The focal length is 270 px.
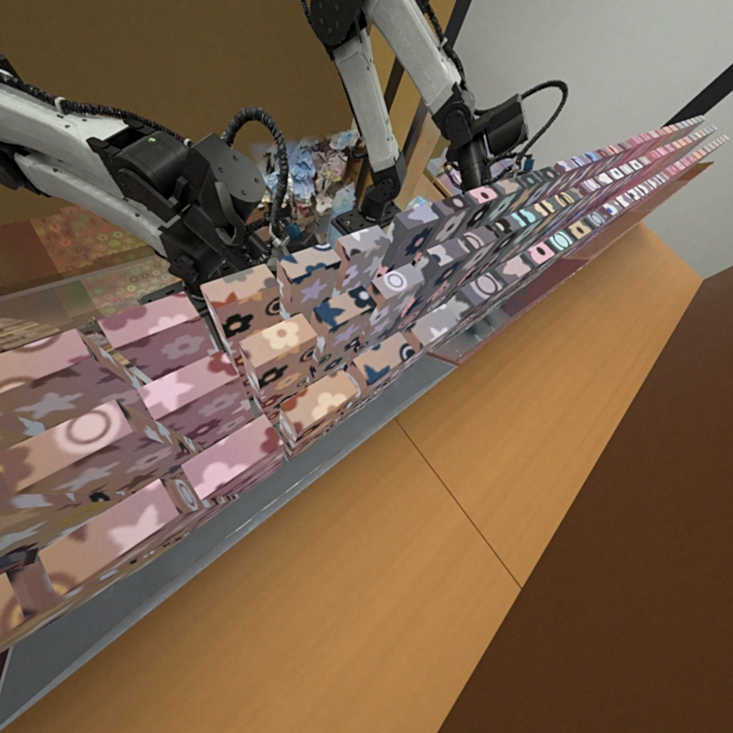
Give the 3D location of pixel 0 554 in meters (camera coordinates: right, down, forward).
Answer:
(-0.133, 0.068, 0.098)

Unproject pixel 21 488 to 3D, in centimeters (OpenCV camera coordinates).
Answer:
(-9.4, 3.3, 7.4)

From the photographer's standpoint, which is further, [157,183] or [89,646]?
[157,183]

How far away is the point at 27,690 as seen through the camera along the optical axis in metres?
0.09

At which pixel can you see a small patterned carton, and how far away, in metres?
[96,493], 0.118 metres

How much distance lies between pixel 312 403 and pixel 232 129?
1.087 feet

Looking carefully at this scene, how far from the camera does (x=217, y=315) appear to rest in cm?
11.3

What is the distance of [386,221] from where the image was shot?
74.8 centimetres

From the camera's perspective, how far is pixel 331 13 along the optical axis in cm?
41.9

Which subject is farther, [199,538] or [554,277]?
[554,277]

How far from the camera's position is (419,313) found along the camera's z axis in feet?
0.78

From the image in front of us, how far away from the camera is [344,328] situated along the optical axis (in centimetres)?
13.0

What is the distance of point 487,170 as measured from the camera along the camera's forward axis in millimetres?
529

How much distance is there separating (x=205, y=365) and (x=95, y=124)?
16.30 inches

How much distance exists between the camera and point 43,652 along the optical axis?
0.10m

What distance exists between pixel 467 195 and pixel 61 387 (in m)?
0.24

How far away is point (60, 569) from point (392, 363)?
0.384 feet

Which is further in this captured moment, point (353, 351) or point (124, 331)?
point (353, 351)
